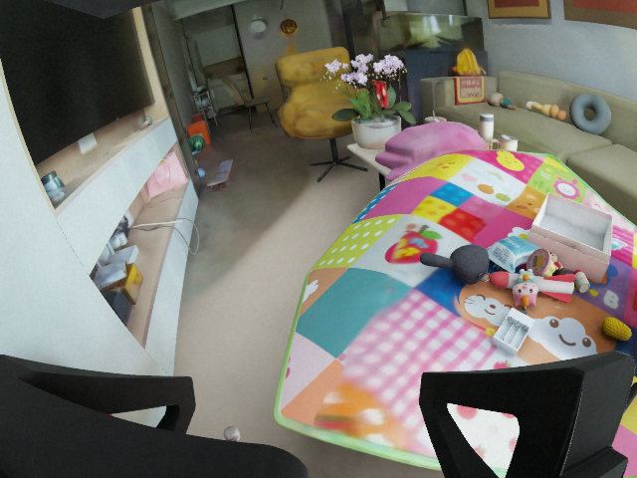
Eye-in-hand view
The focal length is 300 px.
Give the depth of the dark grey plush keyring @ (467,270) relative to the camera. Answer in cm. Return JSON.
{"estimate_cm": 48.7}
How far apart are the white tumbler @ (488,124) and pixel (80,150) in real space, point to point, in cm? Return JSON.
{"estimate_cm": 179.1}
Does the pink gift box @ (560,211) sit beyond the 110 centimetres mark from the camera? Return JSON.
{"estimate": false}
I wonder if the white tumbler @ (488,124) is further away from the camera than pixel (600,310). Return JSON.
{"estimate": true}
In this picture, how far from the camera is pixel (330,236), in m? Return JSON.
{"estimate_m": 1.649}
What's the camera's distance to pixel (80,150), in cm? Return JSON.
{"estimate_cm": 99.0}
